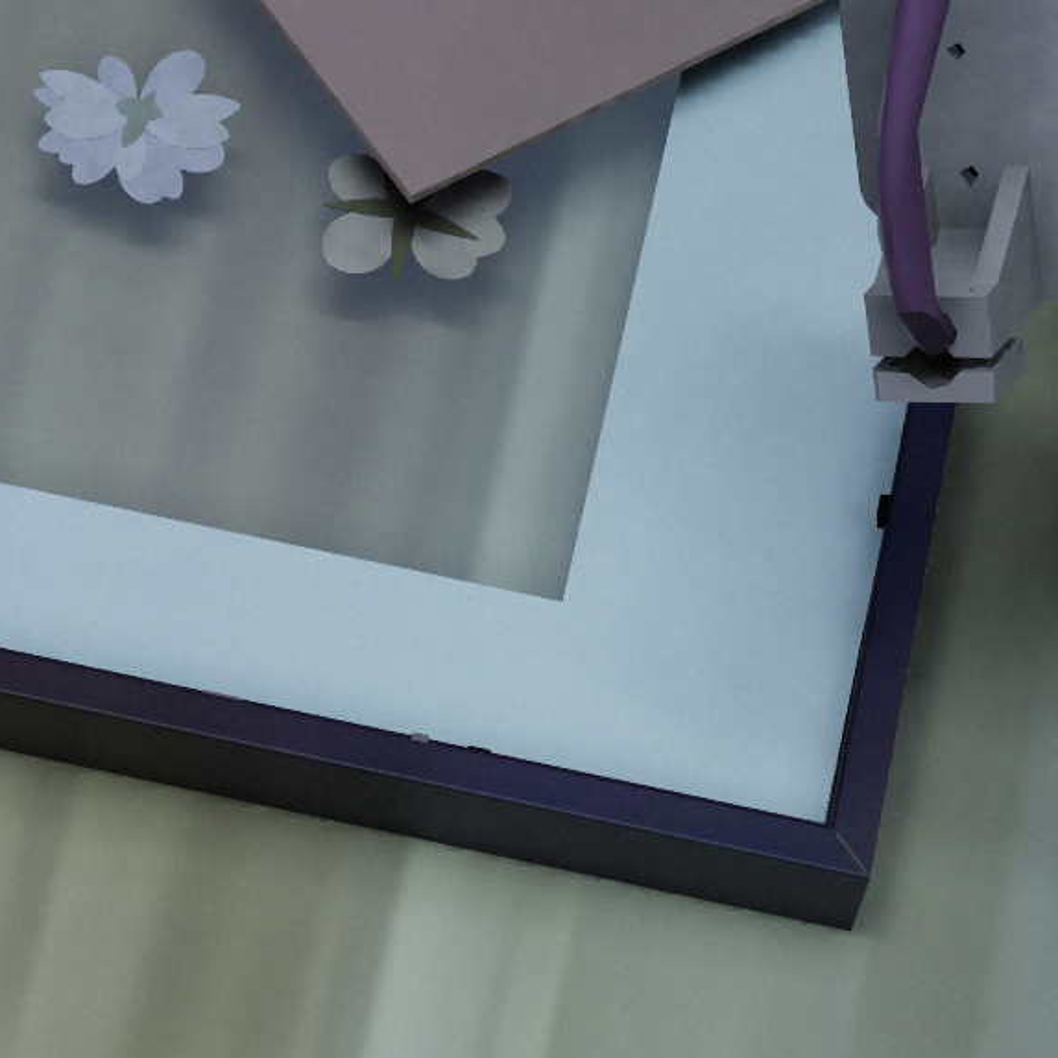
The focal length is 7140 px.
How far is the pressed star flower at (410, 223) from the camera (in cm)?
127.0
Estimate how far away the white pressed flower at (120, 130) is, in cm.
129.8
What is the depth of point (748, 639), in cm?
124.0
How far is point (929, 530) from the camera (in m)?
1.246
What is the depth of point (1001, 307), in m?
1.087
